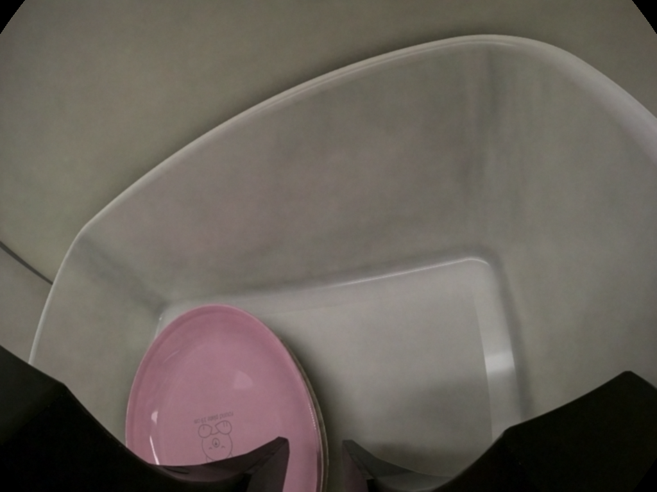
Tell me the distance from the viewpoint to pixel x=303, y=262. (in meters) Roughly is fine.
0.18 meters

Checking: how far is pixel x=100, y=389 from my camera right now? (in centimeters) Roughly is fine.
17 centimeters

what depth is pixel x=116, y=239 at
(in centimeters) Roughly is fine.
18 centimeters

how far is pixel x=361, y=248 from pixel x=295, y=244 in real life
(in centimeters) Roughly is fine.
4 centimeters

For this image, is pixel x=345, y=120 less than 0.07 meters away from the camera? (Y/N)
N

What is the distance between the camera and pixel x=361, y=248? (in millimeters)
167 millimeters

